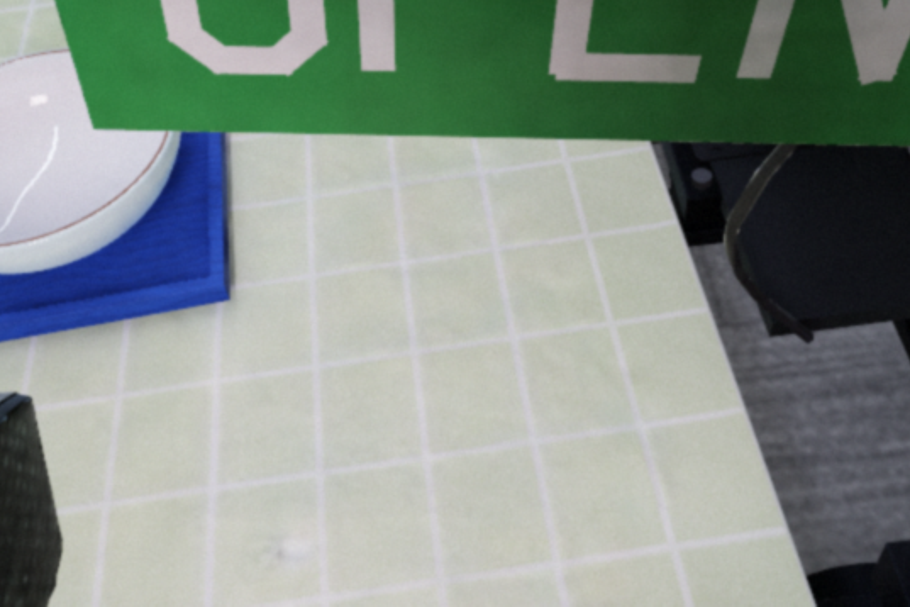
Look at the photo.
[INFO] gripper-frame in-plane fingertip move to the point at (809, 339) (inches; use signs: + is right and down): 5.3, 5.8
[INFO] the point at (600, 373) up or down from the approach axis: down
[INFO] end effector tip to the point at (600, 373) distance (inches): 11.7
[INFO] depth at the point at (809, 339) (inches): 15.8
